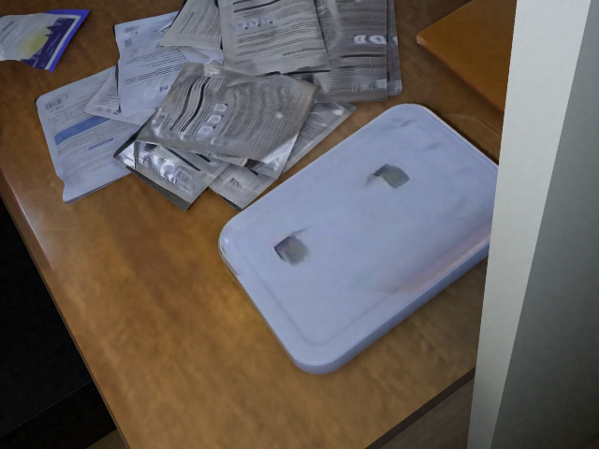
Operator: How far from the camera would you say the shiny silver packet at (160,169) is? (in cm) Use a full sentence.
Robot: In camera coordinates, the shiny silver packet at (160,169) has a depth of 71.6 cm.
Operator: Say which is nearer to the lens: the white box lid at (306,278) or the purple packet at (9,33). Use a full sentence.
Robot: Between the white box lid at (306,278) and the purple packet at (9,33), the lens is nearest to the white box lid.
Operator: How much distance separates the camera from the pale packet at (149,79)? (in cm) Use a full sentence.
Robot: The z-distance from the camera to the pale packet at (149,79) is 79.3 cm.
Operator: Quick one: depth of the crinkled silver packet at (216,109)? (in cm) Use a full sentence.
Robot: From the lens, the crinkled silver packet at (216,109) is about 73.9 cm away.
